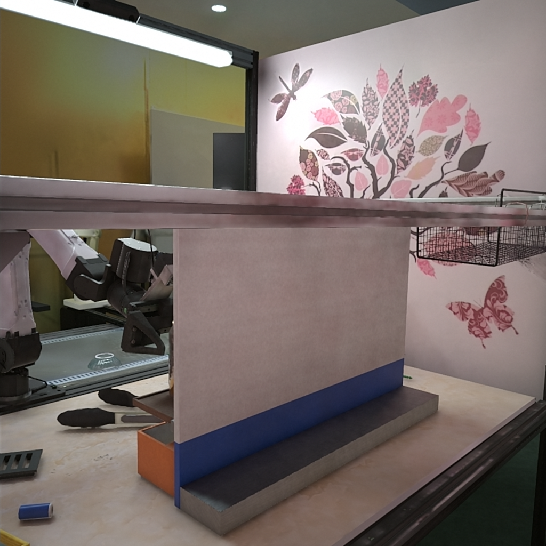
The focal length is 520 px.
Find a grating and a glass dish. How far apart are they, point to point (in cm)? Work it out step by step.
Grating: at (13, 458), depth: about 82.6 cm
Glass dish: at (103, 362), depth: about 130.8 cm
Gap across the image: about 7.0 cm
Depth gap = 130.8 - 82.6 = 48.2 cm
Total distance = sqrt(gap across the image^2 + depth gap^2) = sqrt(7.0^2 + 48.2^2) = 48.7 cm
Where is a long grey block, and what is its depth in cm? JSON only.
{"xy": [313, 402], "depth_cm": 91.1}
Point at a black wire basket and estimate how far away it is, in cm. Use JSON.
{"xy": [497, 258], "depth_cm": 90.1}
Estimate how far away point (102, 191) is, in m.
0.329
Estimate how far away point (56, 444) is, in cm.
90.2
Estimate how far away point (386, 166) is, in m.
1.481
